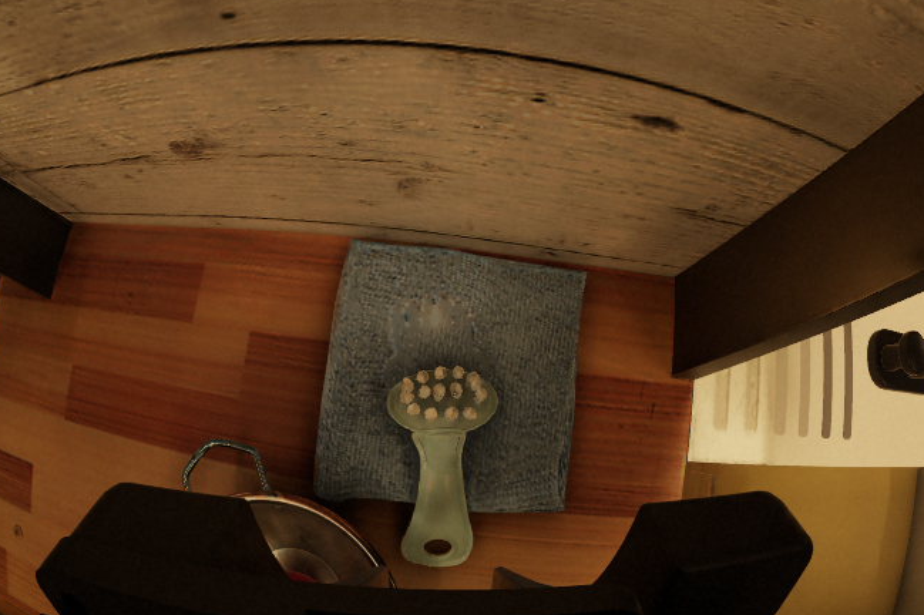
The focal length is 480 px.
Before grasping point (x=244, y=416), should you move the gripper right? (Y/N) N
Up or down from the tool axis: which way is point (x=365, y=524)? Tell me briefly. Shift down.
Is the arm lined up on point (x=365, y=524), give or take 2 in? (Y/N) Y
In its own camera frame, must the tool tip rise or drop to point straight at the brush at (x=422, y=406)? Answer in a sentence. In the wrist camera image, pointing straight at the brush requires the gripper to move up.
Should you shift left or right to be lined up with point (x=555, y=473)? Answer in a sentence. With the gripper as reference, point (x=555, y=473) sits to the right.
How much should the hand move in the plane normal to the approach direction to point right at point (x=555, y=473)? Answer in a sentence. It's 1.7 in right and 0.5 in up in the gripper's frame.
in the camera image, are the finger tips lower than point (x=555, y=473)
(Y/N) Y.
